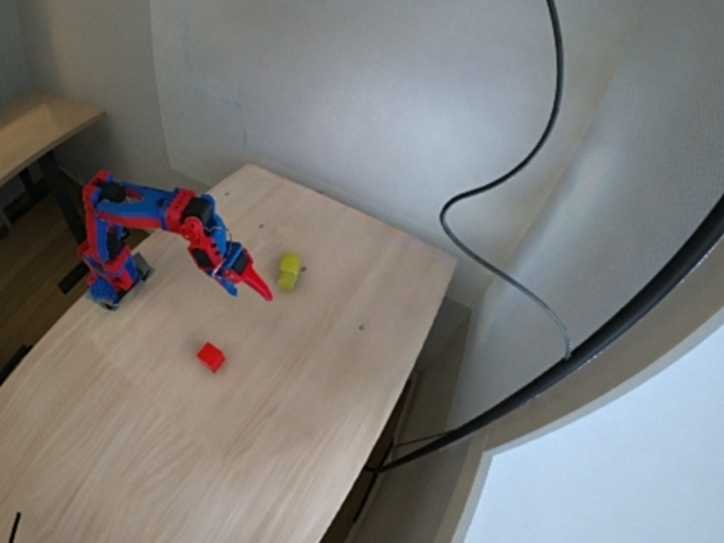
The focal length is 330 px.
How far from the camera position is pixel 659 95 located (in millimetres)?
245

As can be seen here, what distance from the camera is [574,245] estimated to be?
41.6 cm

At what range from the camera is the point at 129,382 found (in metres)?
0.418

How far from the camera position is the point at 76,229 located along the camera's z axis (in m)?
1.140

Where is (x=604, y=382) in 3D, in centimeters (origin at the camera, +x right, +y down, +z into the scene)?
(20.9, 9.7, 22.3)

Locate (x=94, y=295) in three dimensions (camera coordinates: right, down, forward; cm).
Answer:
(-48.7, 4.9, 46.8)

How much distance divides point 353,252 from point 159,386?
44.2cm

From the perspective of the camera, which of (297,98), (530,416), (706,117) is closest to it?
(706,117)

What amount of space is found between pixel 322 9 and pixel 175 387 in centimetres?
72.8

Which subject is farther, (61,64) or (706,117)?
(61,64)

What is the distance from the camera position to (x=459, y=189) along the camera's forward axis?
67.0 centimetres

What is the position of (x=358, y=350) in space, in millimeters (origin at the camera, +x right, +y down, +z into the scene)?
(-6, 131, 537)

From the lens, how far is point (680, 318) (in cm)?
15.8

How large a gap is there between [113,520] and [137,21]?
124.0cm

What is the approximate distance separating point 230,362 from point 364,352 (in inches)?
8.54

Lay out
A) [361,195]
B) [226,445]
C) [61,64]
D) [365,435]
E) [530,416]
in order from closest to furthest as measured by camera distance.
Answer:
1. [530,416]
2. [226,445]
3. [365,435]
4. [361,195]
5. [61,64]

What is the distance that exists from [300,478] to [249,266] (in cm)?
30.4

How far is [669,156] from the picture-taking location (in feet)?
0.739

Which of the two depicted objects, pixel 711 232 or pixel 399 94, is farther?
pixel 399 94

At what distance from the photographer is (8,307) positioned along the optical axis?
103.1 cm

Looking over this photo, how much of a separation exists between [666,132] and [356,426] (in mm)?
556

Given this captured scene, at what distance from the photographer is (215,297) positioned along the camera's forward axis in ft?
1.806

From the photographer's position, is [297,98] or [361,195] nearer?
[297,98]
